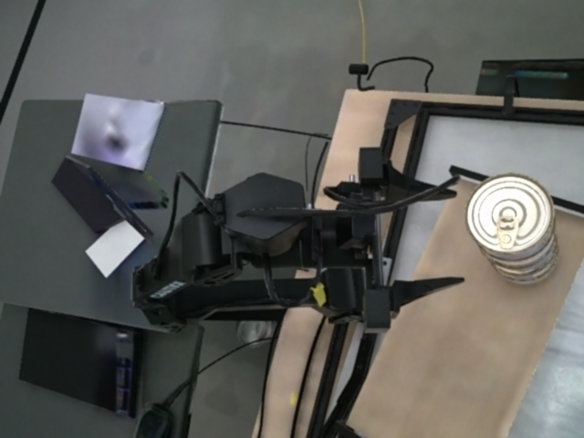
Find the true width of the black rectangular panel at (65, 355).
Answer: 15.6 cm
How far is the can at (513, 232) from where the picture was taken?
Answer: 54.8 cm
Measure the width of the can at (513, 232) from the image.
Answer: 9.0 cm
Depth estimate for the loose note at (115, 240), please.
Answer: 107.8 cm
